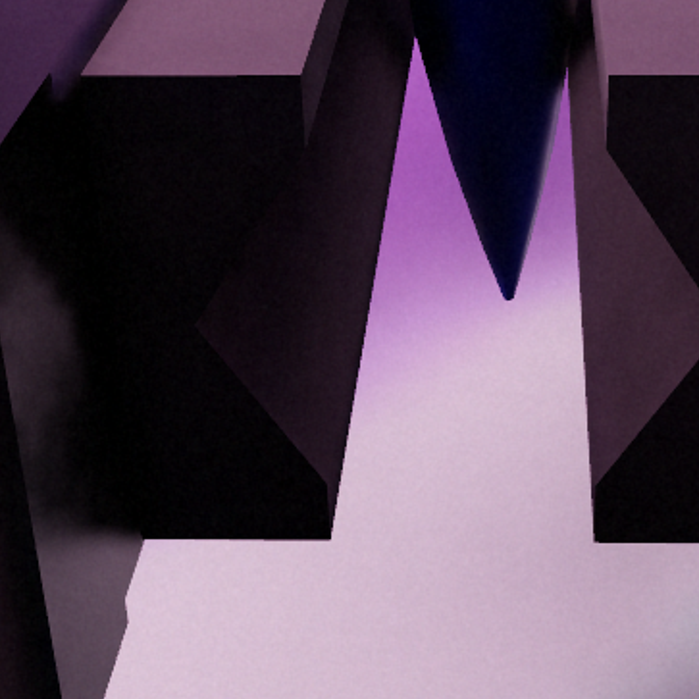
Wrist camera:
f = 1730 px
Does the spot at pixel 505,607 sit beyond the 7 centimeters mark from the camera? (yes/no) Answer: yes
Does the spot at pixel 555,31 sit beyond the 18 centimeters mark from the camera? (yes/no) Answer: no
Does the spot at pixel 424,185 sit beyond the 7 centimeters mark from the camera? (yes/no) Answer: yes
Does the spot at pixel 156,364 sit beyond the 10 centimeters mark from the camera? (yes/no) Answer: no
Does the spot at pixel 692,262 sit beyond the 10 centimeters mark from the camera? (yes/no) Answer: no
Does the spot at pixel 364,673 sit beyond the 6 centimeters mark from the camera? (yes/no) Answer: yes
